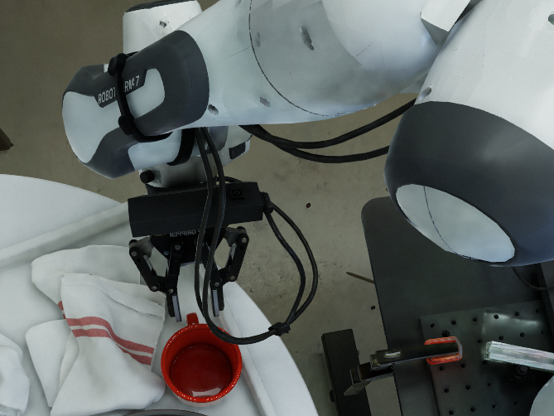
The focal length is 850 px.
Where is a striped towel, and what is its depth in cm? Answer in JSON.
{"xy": [107, 315], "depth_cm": 101.2}
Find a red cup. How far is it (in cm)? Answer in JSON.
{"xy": [204, 379], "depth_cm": 103.2}
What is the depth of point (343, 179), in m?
1.928
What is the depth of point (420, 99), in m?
0.440
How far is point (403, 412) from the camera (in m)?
0.957
